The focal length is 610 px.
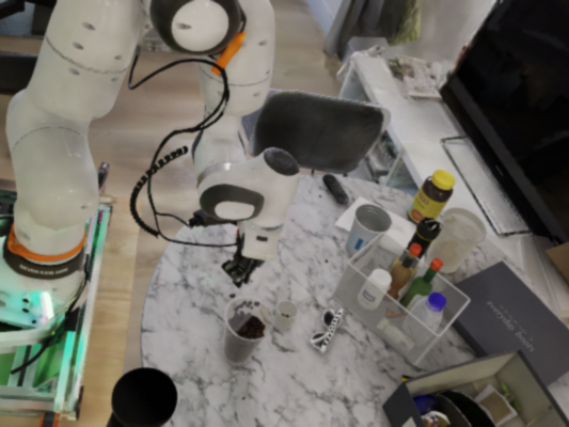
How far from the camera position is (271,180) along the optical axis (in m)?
1.039

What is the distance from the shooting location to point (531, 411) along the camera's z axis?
1.290 meters

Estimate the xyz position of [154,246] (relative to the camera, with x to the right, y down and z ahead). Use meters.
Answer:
(-0.499, 0.125, 2.326)

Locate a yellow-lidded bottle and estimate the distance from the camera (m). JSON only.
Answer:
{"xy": [430, 208], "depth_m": 1.613}

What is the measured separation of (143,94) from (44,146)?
2.190m

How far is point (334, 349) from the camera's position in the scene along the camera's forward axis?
1.326 meters

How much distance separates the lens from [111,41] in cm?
74.9

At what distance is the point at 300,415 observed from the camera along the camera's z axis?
3.936 ft

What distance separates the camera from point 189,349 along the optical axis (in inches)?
48.77

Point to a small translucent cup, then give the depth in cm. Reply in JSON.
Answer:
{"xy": [287, 313], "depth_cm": 134.6}

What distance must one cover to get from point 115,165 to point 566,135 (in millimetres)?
1727

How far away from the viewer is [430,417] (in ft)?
3.874

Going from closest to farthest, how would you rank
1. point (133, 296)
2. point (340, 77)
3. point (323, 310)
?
1. point (323, 310)
2. point (133, 296)
3. point (340, 77)

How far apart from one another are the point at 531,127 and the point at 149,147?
1576 millimetres

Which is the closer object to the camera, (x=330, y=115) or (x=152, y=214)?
(x=330, y=115)

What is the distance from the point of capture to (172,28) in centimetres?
70.7

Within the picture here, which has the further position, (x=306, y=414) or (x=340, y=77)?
(x=340, y=77)

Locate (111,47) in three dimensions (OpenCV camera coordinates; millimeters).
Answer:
(-215, -206, 755)

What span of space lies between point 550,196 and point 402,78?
81.5 centimetres
